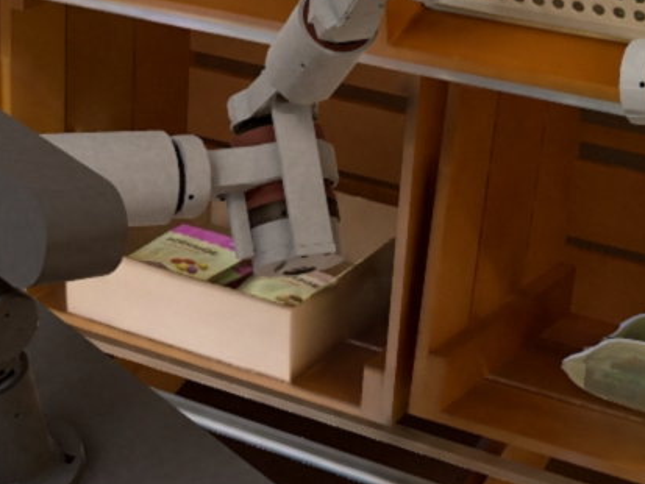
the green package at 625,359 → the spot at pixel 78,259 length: 1104 millimetres
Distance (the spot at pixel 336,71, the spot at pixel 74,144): 189 millimetres
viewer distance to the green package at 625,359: 1727 millimetres
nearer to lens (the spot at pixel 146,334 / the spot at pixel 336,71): The spot at pixel 336,71
